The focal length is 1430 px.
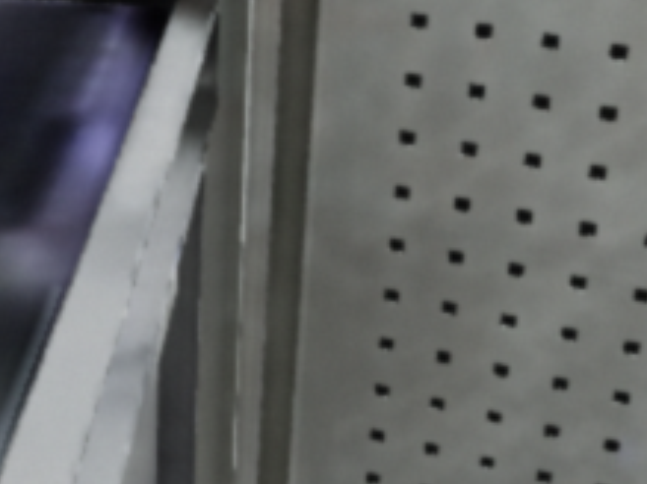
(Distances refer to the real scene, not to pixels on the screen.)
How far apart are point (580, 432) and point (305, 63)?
0.298 metres

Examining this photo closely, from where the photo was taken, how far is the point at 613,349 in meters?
0.906

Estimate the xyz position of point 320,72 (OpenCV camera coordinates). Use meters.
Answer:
(-0.002, -0.104, 0.874)

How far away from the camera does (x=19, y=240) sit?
0.347 meters

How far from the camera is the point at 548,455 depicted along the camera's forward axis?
37.74 inches

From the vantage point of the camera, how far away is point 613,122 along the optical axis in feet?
2.741

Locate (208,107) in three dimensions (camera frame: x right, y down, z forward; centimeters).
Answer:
(-3.9, -4.6, 48.4)

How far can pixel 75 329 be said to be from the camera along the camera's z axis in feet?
0.951

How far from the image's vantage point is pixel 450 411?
0.965 metres

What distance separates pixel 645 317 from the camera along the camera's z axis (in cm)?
88.9

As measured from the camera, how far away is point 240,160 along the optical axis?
94.3cm

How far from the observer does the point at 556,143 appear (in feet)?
2.793

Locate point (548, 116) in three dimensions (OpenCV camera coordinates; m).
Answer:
(0.130, -0.073, 0.845)
